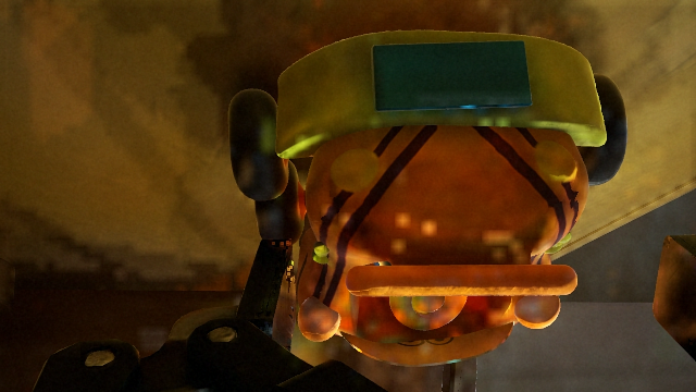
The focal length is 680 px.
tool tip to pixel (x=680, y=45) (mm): 74
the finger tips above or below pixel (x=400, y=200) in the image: below
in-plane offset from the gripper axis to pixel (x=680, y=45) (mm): 54 right / 48 up
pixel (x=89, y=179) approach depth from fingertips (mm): 67
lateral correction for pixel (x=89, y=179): left
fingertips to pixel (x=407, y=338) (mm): 36
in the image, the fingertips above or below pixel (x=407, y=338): above
